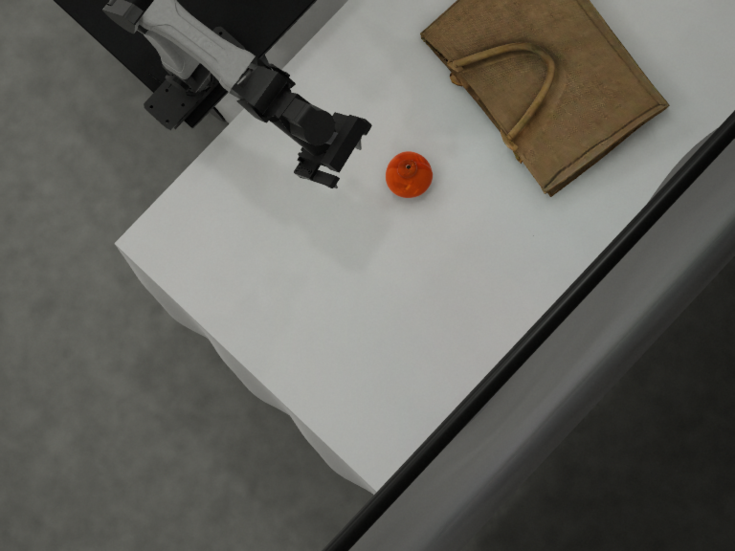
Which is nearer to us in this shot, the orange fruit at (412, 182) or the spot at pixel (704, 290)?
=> the orange fruit at (412, 182)
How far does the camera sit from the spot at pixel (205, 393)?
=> 4.37 metres
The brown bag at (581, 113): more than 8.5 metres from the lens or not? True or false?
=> false
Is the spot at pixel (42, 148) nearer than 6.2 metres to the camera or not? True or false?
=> true
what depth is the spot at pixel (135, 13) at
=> 3.18 metres
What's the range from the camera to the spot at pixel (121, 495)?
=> 4.35 metres
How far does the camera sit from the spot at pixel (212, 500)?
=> 4.33 metres
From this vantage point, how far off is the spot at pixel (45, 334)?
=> 4.43 metres
